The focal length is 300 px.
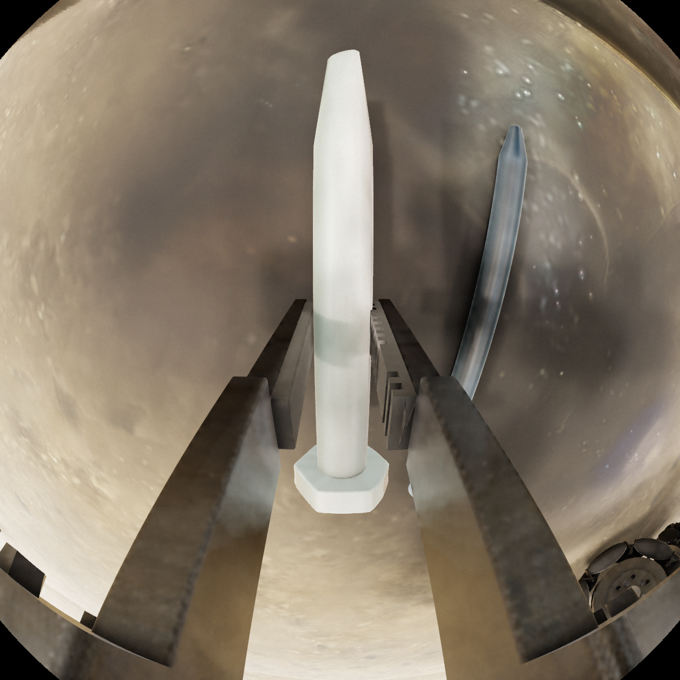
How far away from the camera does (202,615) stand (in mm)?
16

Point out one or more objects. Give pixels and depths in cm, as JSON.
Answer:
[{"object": "off-white hex bolt", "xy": [360, 477], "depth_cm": 9.6}, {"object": "blue-grey metal rod", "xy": [508, 167], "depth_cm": 11.0}]

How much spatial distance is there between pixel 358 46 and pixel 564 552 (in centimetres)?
50.6

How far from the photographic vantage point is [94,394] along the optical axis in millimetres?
162

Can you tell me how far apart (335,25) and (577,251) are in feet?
0.60

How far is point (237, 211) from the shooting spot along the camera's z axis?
5.13 inches

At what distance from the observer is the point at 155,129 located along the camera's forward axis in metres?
0.11

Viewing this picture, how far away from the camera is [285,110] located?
11.5cm

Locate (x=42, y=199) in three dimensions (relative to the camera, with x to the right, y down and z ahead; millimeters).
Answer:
(-203, -96, 119)

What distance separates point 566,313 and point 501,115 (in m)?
0.12

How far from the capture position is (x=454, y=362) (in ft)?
0.50

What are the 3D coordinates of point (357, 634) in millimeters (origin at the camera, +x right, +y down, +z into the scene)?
(24, 412, 282)

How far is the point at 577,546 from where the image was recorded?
0.23m

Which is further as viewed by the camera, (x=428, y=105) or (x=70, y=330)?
(x=70, y=330)

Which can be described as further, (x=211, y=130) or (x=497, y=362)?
(x=497, y=362)

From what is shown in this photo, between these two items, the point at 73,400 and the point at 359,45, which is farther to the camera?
the point at 73,400

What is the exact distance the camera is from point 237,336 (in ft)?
0.49

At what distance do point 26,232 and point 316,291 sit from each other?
0.23m
